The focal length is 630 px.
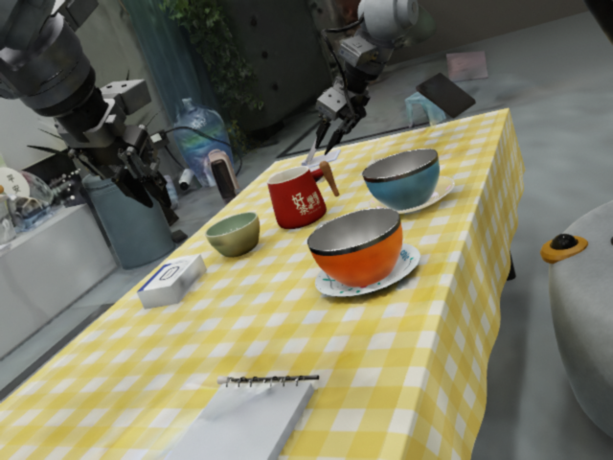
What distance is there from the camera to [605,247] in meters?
0.940

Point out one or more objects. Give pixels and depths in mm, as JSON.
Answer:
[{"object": "blue steel bowl", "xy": [399, 186], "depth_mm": 961}, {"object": "white ring binder", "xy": [266, 423], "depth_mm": 583}, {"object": "red mug", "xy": [294, 186], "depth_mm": 1064}, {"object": "small white box", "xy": [177, 280], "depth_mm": 964}, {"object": "thin black slab", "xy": [453, 107], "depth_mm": 1288}, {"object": "orange steel bowl", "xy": [343, 256], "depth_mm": 760}]

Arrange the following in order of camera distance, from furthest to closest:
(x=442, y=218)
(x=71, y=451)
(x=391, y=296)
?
(x=442, y=218)
(x=391, y=296)
(x=71, y=451)

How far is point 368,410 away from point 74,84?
15.79 inches

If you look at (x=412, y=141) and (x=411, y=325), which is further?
(x=412, y=141)

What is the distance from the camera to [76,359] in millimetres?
889

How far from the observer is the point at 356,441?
54.3 cm

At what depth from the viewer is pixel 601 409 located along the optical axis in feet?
2.798

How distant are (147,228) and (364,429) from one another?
1969mm

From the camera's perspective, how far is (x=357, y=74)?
1151mm

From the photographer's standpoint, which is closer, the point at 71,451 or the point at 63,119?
the point at 63,119

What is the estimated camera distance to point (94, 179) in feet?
7.656

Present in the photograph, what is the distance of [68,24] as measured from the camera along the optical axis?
58.1cm

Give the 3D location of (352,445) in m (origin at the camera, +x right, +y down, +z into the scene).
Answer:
(0.039, 0.183, 0.540)

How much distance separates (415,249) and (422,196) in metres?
0.174

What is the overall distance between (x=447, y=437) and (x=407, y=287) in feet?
0.645

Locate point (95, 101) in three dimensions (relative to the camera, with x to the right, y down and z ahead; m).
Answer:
(-0.206, -0.126, 0.620)

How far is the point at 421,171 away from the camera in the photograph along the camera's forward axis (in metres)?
0.956
